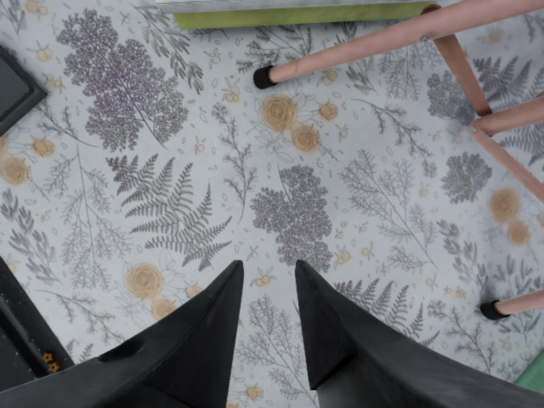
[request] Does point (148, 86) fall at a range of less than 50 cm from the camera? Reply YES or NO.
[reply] YES
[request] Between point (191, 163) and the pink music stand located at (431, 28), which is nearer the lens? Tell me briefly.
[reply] The pink music stand located at (431, 28), I think.
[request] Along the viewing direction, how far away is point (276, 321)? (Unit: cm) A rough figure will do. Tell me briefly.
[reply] Depth: 26 cm.
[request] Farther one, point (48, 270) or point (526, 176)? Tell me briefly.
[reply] Farther: point (48, 270)
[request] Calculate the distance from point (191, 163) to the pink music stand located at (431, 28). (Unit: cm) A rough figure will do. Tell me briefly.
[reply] Close to 22 cm.
